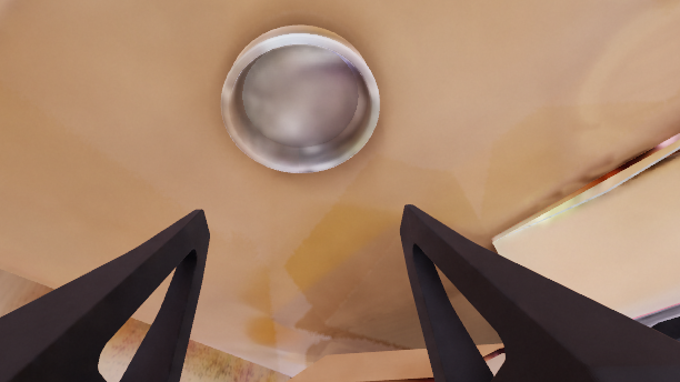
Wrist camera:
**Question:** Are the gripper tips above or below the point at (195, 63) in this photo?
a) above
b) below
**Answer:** b

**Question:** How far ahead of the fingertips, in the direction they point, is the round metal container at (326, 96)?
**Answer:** 3 inches.

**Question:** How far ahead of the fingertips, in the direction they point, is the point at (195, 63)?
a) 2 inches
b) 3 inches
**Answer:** b

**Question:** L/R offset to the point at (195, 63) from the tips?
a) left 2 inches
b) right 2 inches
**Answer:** a

